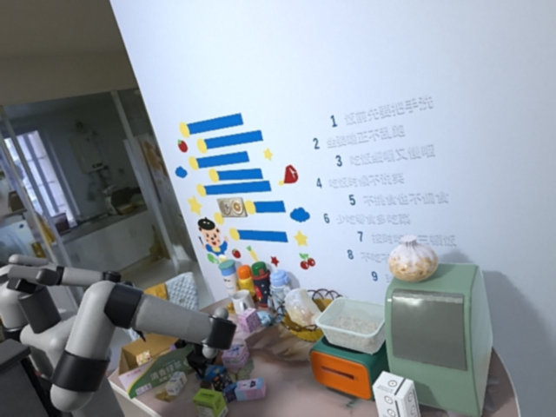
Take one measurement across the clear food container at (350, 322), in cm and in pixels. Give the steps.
True size ≈ 14.6 cm
Edges: (347, 348), (355, 299)
Size in the image = √((355 - 347)² + (348 - 299)²) = 50 px
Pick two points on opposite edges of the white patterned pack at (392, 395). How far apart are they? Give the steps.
True size ≈ 9.4 cm
Edges: (375, 399), (415, 391)
Size in the image = √((415 - 375)² + (399 - 391)²) = 41 px
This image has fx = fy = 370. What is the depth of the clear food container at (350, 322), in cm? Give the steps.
Distance from the camera = focal length × true size / size in the image = 370 × 14.6 / 50 = 108.0 cm
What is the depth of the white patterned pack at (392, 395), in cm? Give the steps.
Distance from the camera = focal length × true size / size in the image = 370 × 9.4 / 41 = 84.8 cm
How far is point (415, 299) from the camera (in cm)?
89.5
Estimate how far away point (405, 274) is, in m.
0.92
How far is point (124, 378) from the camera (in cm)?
123.7
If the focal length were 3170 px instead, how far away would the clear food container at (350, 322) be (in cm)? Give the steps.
Distance from the camera = focal length × true size / size in the image = 3170 × 14.6 / 50 = 925.6 cm
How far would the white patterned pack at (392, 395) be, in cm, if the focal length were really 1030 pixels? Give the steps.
Distance from the camera = focal length × true size / size in the image = 1030 × 9.4 / 41 = 236.1 cm
